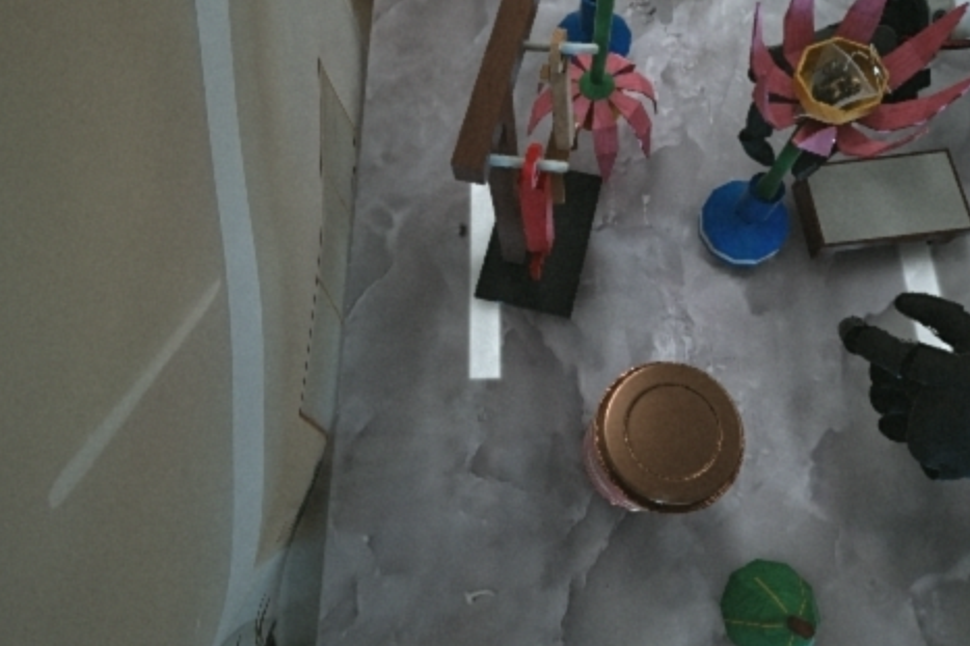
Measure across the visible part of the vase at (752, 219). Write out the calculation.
Real span ≈ 8.7 cm
Opposite edges: (698, 219), (789, 219)
Span in the image = 789 - 698 = 91 px
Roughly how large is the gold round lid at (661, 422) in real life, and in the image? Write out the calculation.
Real span ≈ 9.1 cm
Opposite edges: (621, 382), (724, 485)
Span in the image = √((724 - 621)² + (485 - 382)²) = 146 px
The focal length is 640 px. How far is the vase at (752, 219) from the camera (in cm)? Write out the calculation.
Depth = focal length · real span / span in the image = 640 · 8.7 / 91 = 61.2 cm
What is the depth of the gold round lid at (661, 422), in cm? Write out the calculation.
Depth = focal length · real span / span in the image = 640 · 9.1 / 146 = 39.9 cm
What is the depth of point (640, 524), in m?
0.582
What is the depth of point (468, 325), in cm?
64.6
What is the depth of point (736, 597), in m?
0.546
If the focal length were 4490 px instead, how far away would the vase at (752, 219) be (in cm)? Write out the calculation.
Depth = focal length · real span / span in the image = 4490 · 8.7 / 91 = 429.3 cm
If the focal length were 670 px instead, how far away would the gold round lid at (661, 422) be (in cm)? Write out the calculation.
Depth = focal length · real span / span in the image = 670 · 9.1 / 146 = 41.8 cm
